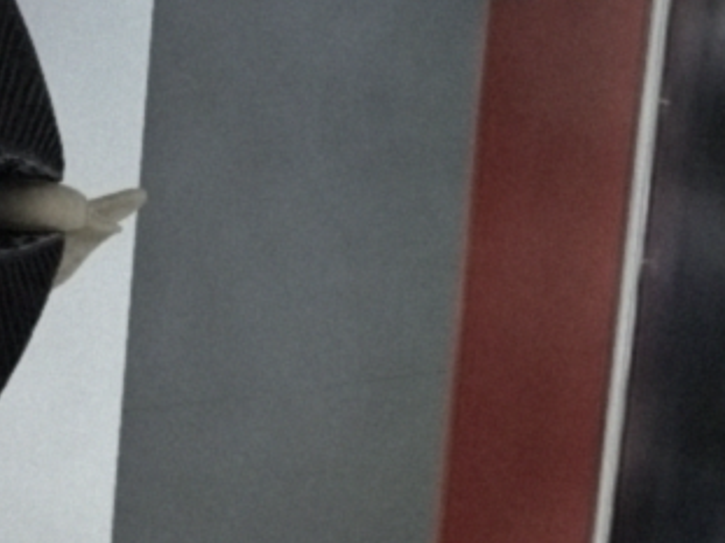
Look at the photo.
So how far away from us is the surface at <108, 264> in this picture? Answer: 0.60 meters
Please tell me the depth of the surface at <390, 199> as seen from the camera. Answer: 2.01 meters
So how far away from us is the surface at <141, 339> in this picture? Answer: 1.59 meters
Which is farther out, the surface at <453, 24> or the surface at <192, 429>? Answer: the surface at <453, 24>
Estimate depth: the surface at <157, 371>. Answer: 1.62 meters
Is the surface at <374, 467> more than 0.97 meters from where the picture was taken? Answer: yes
